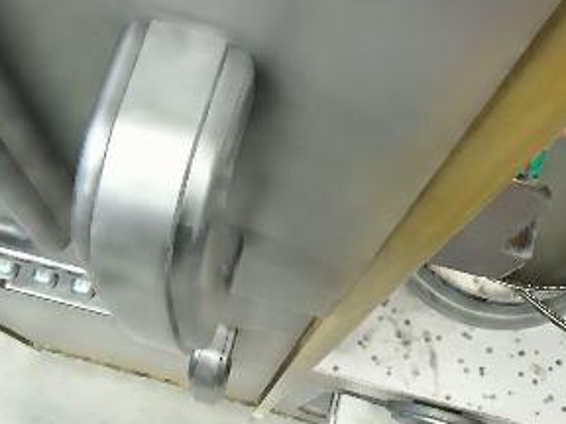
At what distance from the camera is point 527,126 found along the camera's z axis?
0.404 ft

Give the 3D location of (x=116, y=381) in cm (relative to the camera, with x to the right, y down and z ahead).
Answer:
(-19.4, 19.8, 100.2)

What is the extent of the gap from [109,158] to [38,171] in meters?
0.074

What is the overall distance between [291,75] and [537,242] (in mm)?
372

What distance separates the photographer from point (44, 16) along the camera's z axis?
12.0cm

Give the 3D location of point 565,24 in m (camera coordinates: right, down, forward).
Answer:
(0.030, -0.020, 0.098)

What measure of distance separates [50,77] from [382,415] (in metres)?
0.481

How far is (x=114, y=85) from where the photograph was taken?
11.1 centimetres

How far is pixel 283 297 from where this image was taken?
0.864 feet

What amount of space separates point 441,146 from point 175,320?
1.97 inches

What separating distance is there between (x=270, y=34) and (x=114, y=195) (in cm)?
2.8

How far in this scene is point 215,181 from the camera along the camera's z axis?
0.110 metres

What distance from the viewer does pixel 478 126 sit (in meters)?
0.127

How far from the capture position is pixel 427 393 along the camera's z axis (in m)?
0.460

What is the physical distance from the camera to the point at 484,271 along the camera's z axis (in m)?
0.254

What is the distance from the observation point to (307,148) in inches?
5.52

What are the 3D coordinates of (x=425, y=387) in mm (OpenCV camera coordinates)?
(75, 93, 461)

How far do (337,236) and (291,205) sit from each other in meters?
0.017
